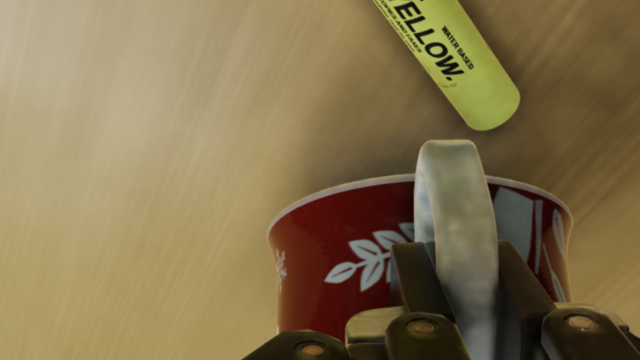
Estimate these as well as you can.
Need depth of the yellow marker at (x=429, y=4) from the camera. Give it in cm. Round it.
Somewhere near 19 cm.

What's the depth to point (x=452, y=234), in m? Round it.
Somewhere near 0.15 m.

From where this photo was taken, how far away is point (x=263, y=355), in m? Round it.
The depth is 0.12 m.

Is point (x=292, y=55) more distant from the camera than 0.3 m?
No

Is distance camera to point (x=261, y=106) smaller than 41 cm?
Yes

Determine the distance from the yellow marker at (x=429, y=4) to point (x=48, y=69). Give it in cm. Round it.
Around 11 cm.

